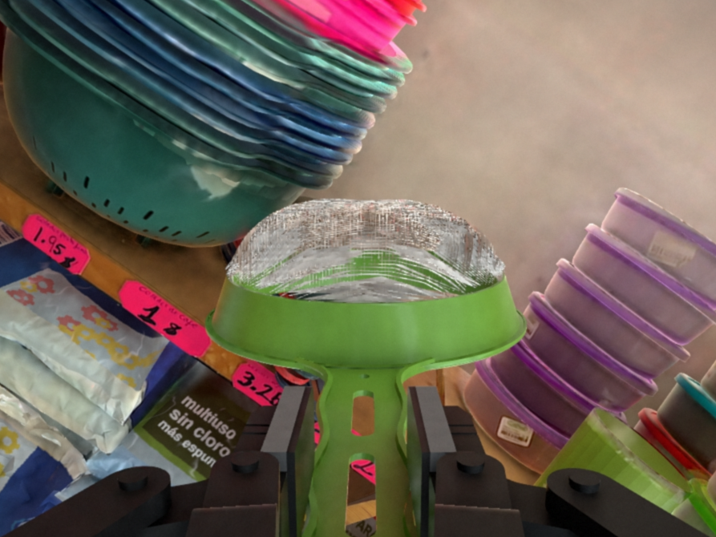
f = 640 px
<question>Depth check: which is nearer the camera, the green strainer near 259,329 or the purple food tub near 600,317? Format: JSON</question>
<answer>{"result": "green strainer"}</answer>
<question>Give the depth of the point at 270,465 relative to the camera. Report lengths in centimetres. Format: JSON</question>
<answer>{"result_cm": 11.4}</answer>
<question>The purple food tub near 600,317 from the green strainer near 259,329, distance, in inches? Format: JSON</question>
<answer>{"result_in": 13.4}</answer>
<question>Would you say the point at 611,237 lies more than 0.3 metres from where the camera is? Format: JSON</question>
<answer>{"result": true}</answer>
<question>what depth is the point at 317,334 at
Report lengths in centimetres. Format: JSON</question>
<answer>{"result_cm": 24.1}</answer>
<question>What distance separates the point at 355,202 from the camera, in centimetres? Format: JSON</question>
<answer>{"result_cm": 28.3}</answer>
